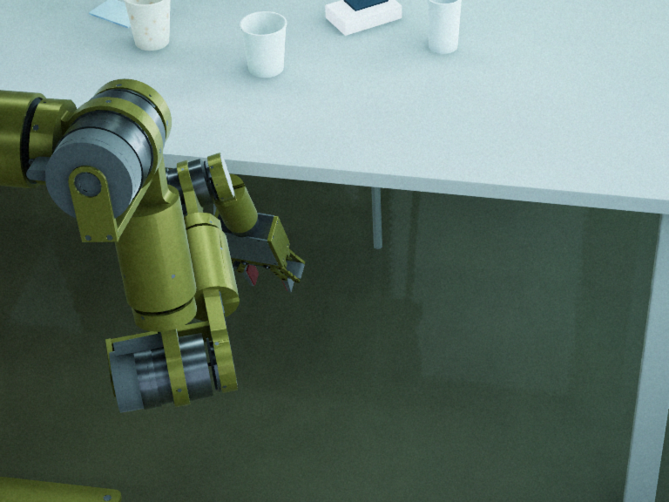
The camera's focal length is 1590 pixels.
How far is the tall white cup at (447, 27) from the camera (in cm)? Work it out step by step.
Actual size ≈ 4.7 cm
Edge pixels: (428, 27), (459, 27)
Size in pixels = 459 − 428 = 31 px
Depth = focal length × actual size / size in pixels = 1590 × 4.7 / 31 = 241.1 cm
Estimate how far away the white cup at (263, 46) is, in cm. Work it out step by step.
Actual size ≈ 10.1 cm
Edge pixels: (263, 11), (263, 77)
Size in pixels = 77 − 11 = 66 px
Depth = focal length × actual size / size in pixels = 1590 × 10.1 / 66 = 243.3 cm
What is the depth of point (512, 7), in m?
2.580
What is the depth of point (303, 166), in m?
2.252
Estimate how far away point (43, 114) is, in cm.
165.9
